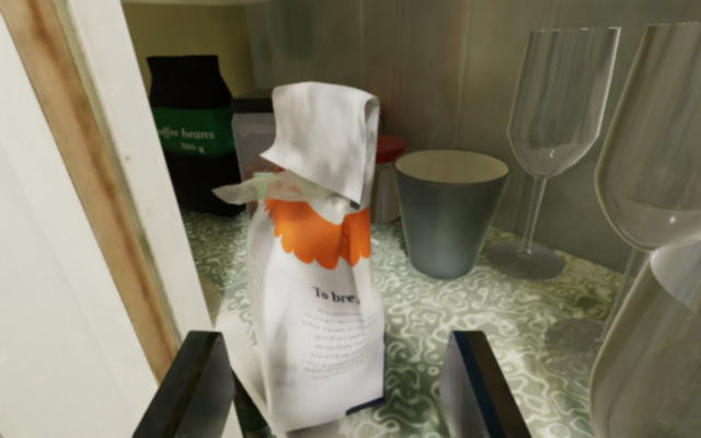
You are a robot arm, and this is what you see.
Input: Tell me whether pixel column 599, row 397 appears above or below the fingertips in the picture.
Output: below
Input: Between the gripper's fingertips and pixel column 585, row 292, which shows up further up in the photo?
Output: pixel column 585, row 292
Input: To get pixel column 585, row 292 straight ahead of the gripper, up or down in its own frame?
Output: down
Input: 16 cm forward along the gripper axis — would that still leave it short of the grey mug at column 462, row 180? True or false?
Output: true
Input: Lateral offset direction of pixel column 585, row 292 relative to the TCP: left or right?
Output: right
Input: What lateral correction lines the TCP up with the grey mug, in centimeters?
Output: 11.3 cm right
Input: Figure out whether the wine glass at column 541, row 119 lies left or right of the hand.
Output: right
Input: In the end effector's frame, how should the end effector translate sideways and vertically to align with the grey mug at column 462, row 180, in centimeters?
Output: 11.3 cm right and 6.6 cm down
